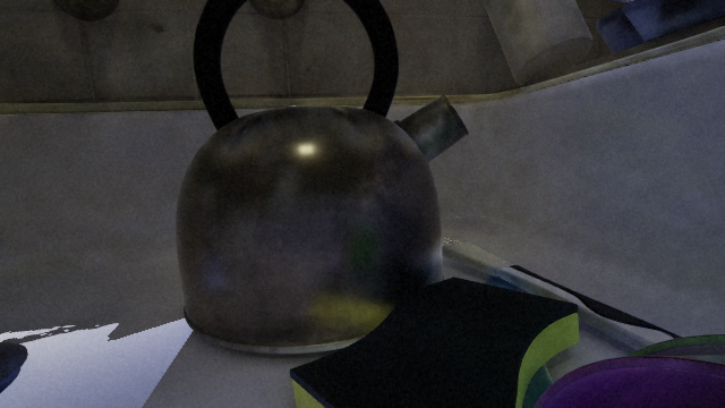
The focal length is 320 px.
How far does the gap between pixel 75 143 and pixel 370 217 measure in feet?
1.204

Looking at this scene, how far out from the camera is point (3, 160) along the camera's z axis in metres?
0.336

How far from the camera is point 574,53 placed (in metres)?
0.341

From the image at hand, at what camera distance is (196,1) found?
37.2 centimetres

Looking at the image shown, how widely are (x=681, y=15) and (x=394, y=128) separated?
0.202m

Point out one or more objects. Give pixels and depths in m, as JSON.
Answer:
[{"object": "steel kettle", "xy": [317, 196], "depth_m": 0.158}]

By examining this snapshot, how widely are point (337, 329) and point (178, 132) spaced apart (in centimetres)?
31.0

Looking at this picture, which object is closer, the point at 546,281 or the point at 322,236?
the point at 322,236

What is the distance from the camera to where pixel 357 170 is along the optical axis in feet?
0.544

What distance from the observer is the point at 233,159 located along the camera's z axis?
0.549 ft

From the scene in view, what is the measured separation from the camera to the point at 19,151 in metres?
0.338

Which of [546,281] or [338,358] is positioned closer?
[338,358]

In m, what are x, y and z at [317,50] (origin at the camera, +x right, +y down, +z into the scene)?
(-0.055, -0.190, 0.400)

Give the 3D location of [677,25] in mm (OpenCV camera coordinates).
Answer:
(211, -119, 216)

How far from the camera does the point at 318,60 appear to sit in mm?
402

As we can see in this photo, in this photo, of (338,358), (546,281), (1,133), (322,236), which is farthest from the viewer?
(1,133)

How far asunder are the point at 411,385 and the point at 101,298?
0.857 ft

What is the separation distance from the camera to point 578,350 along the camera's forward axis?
0.519ft
